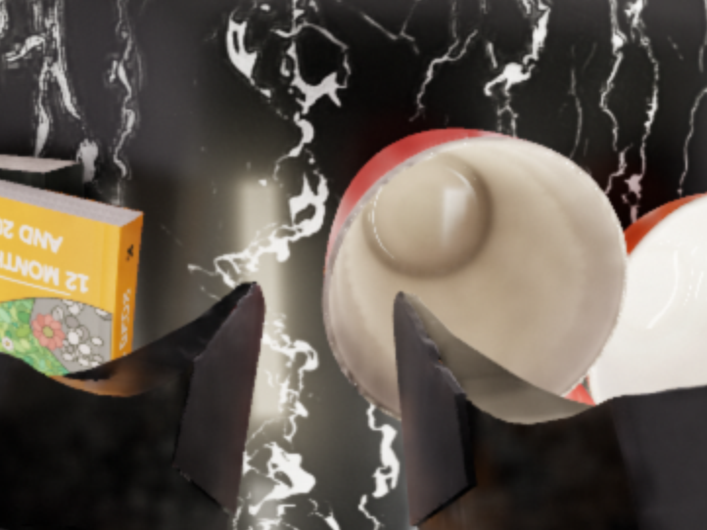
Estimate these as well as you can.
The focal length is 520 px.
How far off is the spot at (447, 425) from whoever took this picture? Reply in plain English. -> The distance from the camera to the spot at (447, 425) comes out to 8 cm.
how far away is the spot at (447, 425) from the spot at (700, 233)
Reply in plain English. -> Straight-line distance, the spot at (700, 233) to the spot at (447, 425): 21 cm.
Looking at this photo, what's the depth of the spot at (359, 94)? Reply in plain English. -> The spot at (359, 94) sits 21 cm from the camera.
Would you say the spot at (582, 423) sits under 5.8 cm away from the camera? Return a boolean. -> true
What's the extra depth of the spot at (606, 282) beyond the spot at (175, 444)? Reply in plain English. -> The spot at (606, 282) is more remote from the camera than the spot at (175, 444) by 6 cm.
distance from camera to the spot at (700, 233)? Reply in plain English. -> Seen from the camera, the spot at (700, 233) lies at a depth of 21 cm.
